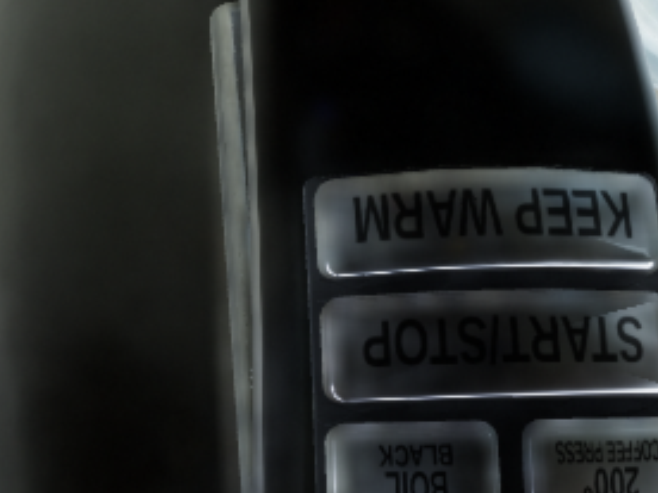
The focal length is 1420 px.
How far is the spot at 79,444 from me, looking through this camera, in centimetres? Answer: 19.1 cm
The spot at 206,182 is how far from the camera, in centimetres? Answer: 21.5 cm
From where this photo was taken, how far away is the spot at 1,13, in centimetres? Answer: 27.4 cm
